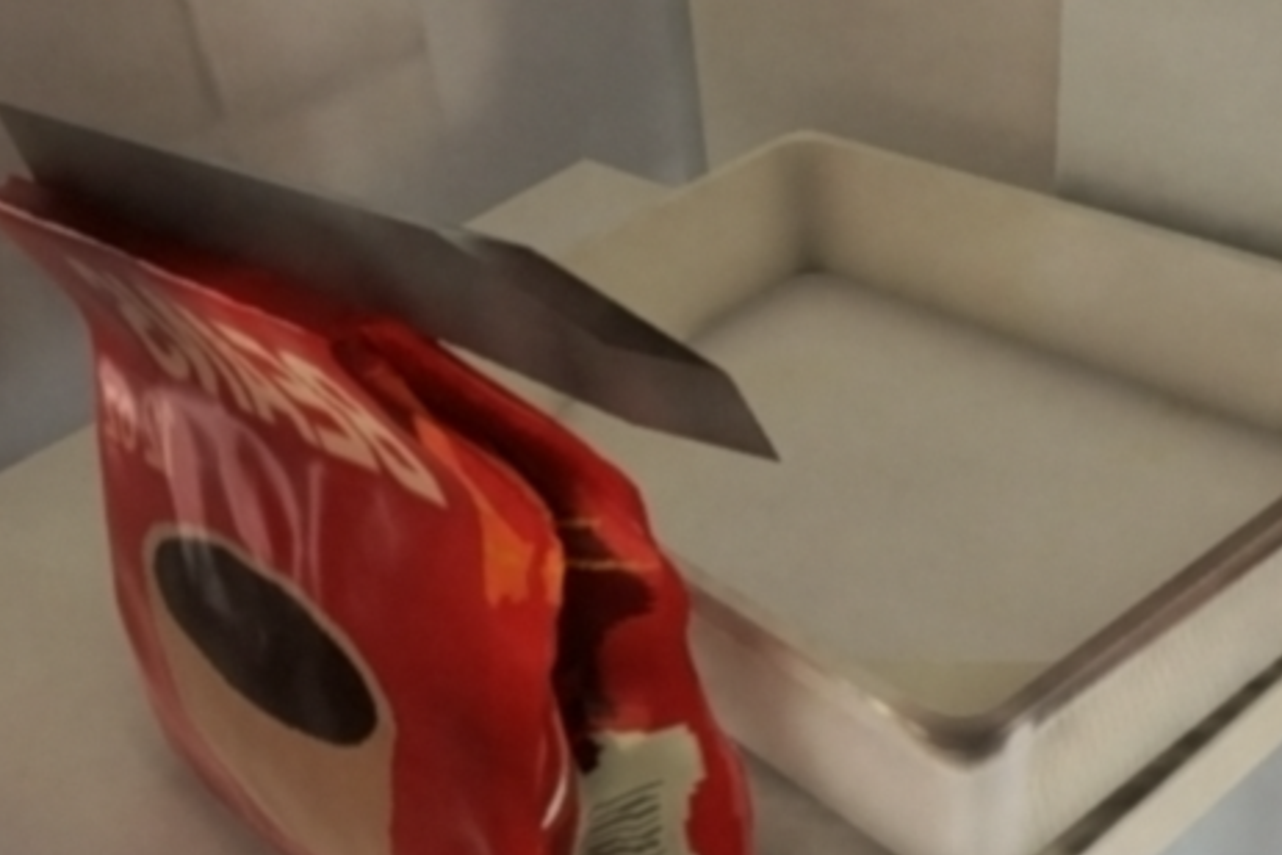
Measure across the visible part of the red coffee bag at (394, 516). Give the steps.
Real span ≈ 17.1 cm
Endpoints: (10, 171), (752, 839)
Span in the image = √((752 - 10)² + (839 - 171)²) = 998 px
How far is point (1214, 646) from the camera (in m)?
0.312
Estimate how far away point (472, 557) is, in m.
0.230
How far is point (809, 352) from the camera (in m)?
0.443
